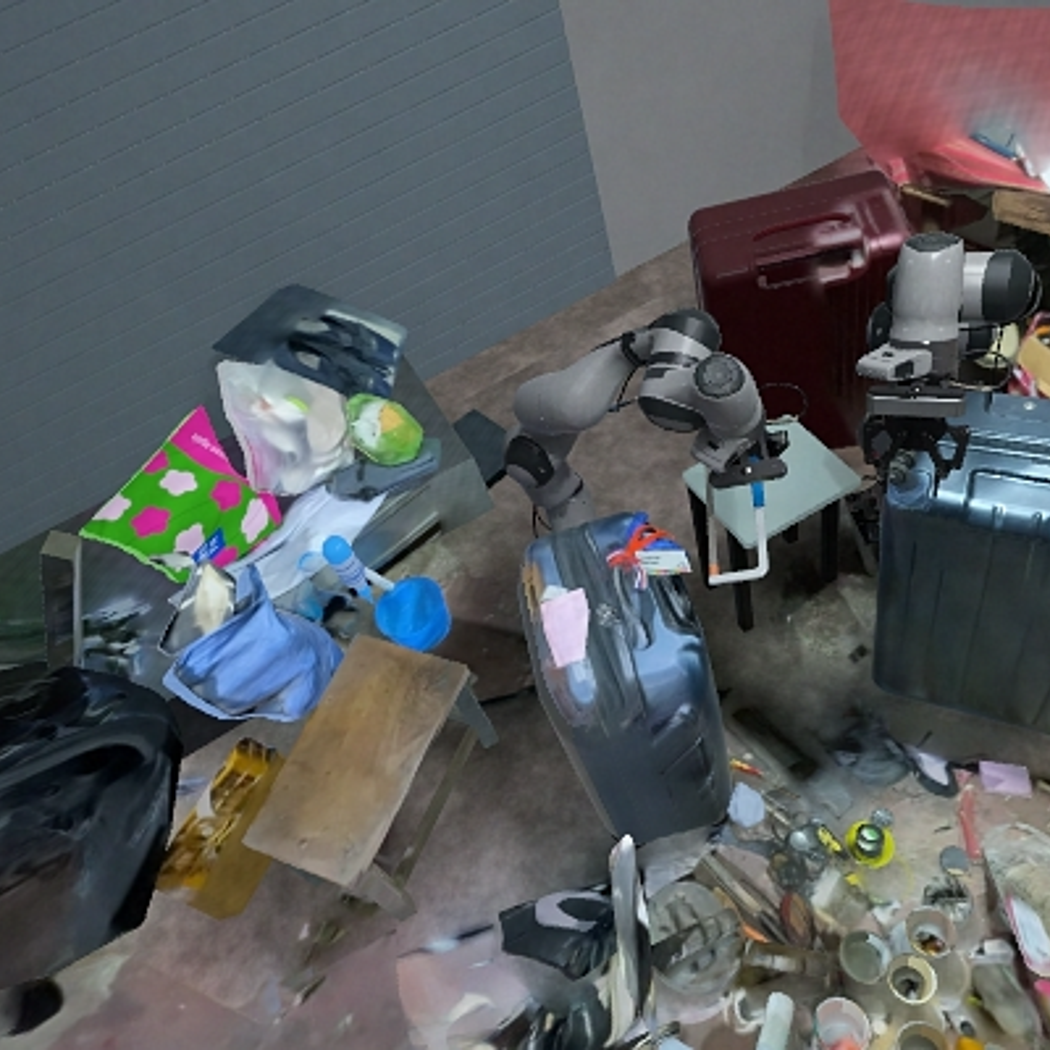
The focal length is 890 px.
Question: Actual length of the dark blue suitcase at (660, 746), please.
A) 34 centimeters B) 231 centimeters C) 122 centimeters D) 64 centimeters
Answer: D

Question: How much is the width of the dark blue suitcase at (660, 746)?
A) 28 centimeters B) 16 centimeters
Answer: A

Question: How far into the scene is the blue hacksaw, counting from the camera?
A) 316 centimeters B) 154 centimeters C) 75 centimeters
Answer: B

Question: Out of the pink rectangular panel at (904, 103) and the dark blue suitcase at (660, 746), which is closer in?
A) the pink rectangular panel B) the dark blue suitcase
Answer: B

